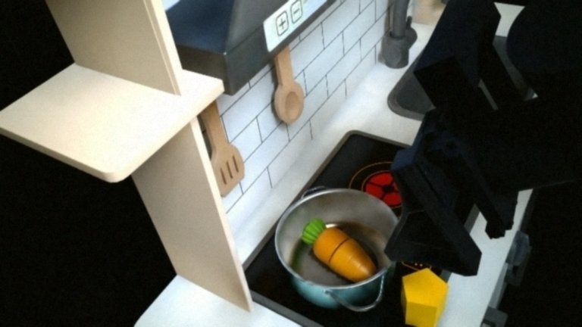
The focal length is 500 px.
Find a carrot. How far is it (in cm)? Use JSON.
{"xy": [347, 264], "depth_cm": 48.5}
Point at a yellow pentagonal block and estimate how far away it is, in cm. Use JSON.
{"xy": [427, 306], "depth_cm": 43.5}
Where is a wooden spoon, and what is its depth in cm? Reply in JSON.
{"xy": [292, 93], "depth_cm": 55.1}
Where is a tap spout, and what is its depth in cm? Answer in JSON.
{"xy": [398, 22], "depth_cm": 72.9}
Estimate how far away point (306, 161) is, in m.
0.648
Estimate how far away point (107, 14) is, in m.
0.302
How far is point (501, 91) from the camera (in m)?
0.302
